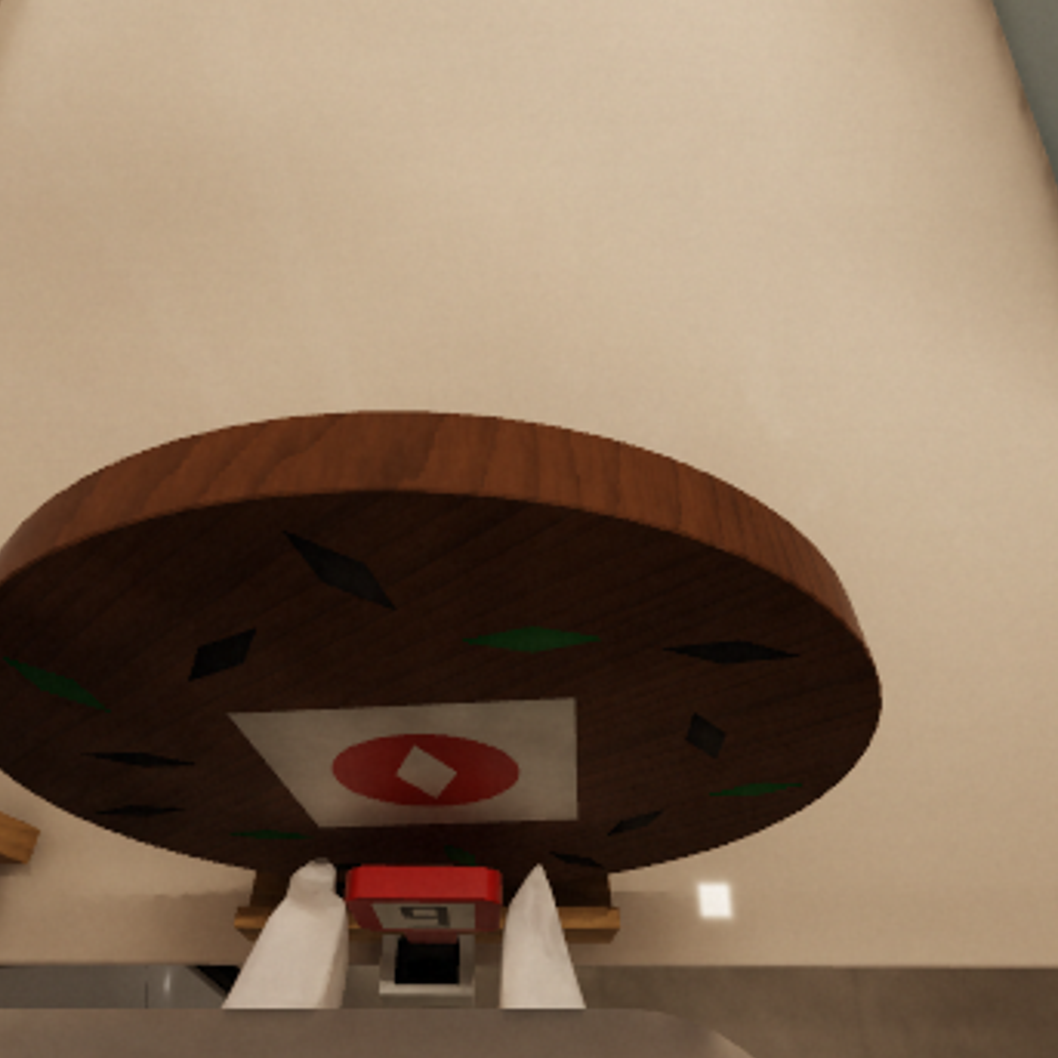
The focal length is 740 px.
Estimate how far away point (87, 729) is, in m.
0.106
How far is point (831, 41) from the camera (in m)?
0.333
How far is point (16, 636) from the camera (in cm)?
8.7
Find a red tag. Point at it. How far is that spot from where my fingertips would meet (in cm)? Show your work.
Where the fingertips would meet: at (428, 884), depth: about 13.7 cm
Red tag: at (421, 905), depth: about 12.3 cm
Forward = object depth - fingertip depth = 12.3 - 13.7 = -1.4 cm
Right of the fingertips: about 0.0 cm
Down from the fingertips: about -0.4 cm
Total distance = sqrt(forward^2 + right^2 + down^2) = sqrt((-1.4)^2 + 0.0^2 + (-0.4)^2) = 1.5 cm
